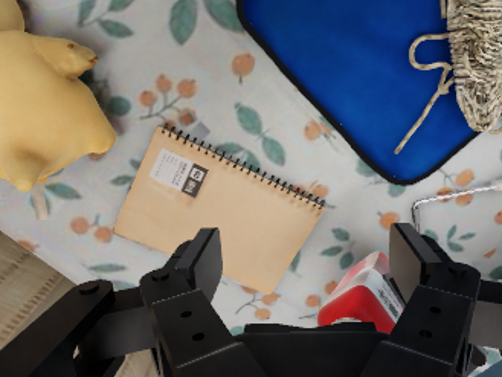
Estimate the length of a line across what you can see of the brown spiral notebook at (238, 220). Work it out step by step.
True size ≈ 20.6 cm
Opposite edges: (136, 177), (300, 247)
Size in the image = sqrt((300 - 136)^2 + (247 - 177)^2) = 178 px
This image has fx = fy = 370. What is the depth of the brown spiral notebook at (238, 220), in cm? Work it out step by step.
Distance = focal length * true size / size in the image = 370 * 20.6 / 178 = 42.8 cm
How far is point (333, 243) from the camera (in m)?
0.454
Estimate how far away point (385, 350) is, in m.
0.065
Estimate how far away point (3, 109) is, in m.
0.290
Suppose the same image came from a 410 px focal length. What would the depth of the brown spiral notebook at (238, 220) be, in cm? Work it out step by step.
Distance = focal length * true size / size in the image = 410 * 20.6 / 178 = 47.4 cm
